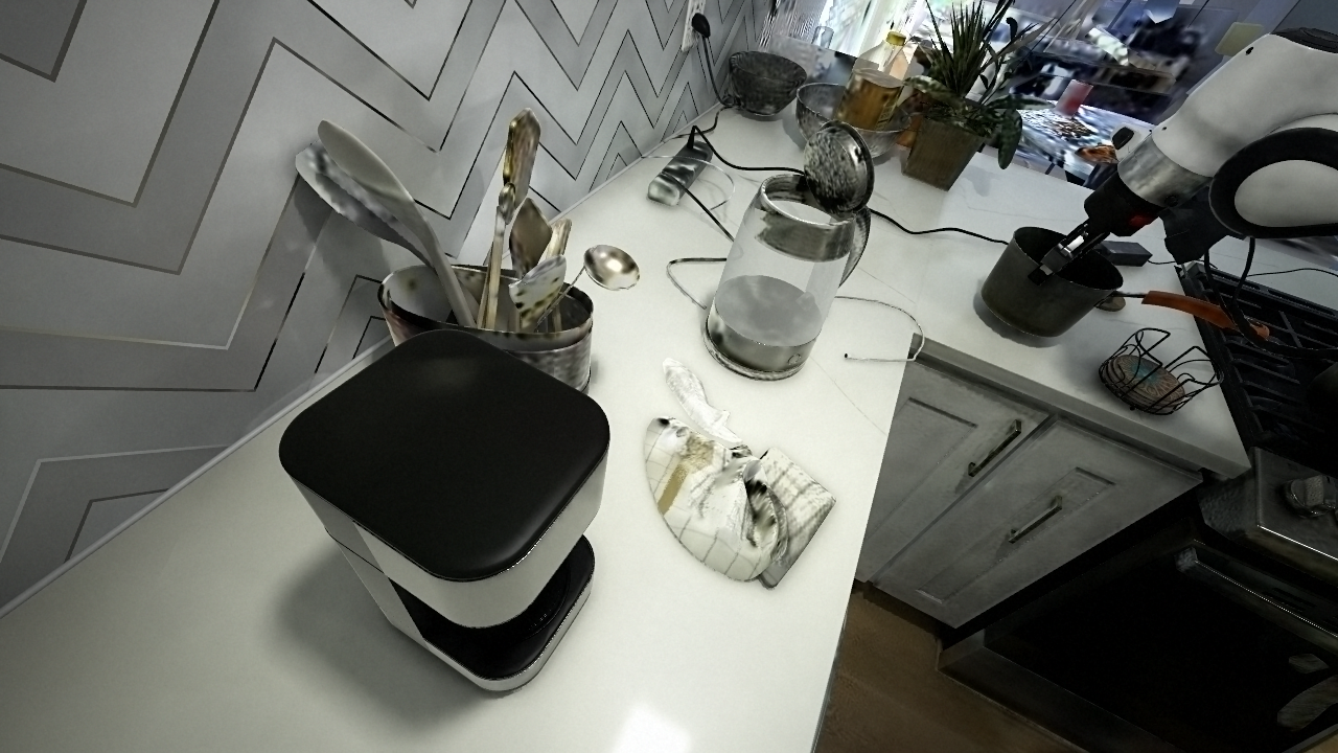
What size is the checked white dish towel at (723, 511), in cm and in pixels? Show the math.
True size ≈ 20.9 cm
Edges: (676, 419), (756, 575)
Apparent size = sqrt((756 - 676)^2 + (575 - 419)^2) = 175 px
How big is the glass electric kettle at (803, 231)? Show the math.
True size ≈ 30.7 cm
Edges: (736, 361), (857, 130)
Apparent size = sqrt((857 - 736)^2 + (361 - 130)^2) = 261 px
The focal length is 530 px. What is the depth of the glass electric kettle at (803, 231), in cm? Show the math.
Depth = focal length * true size / apparent size = 530 * 30.7 / 261 = 62.3 cm
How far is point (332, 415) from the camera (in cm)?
31.8
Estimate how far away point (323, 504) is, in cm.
29.7
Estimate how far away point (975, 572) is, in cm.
120.0
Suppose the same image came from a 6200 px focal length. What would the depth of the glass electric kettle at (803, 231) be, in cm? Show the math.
Depth = focal length * true size / apparent size = 6200 * 30.7 / 261 = 729.3 cm
